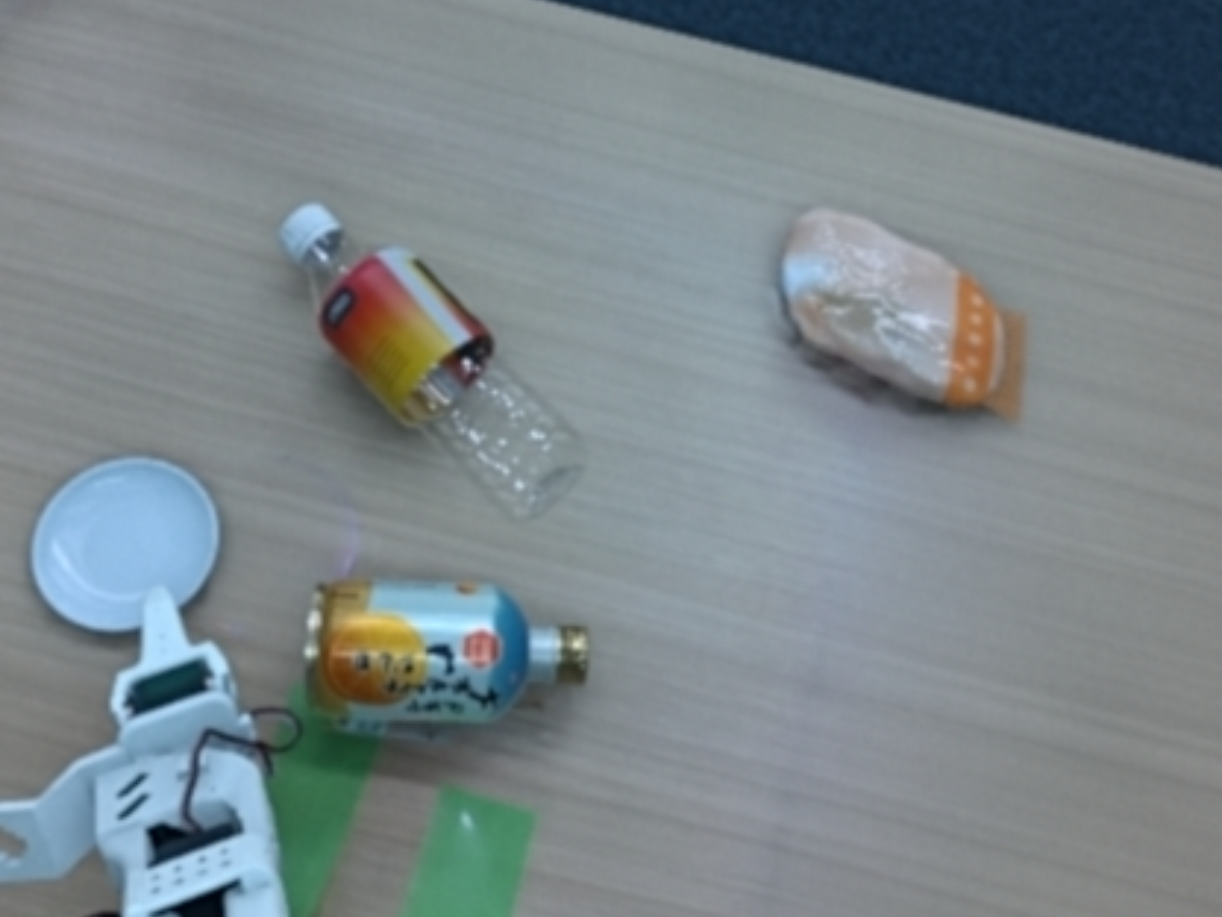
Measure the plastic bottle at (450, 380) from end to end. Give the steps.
Real size ≈ 19.6 cm
Opposite edges: (311, 241), (566, 496)
Size in pixels = sqrt((566 - 311)^2 + (496 - 241)^2) = 361 px
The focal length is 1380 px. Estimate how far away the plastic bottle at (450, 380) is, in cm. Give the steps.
Distance = focal length * real size / size in pixels = 1380 * 19.6 / 361 = 74.9 cm
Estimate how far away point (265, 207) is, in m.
0.815
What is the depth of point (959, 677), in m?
0.727
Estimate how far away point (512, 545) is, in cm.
73.4
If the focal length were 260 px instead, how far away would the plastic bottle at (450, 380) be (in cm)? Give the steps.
Distance = focal length * real size / size in pixels = 260 * 19.6 / 361 = 14.1 cm
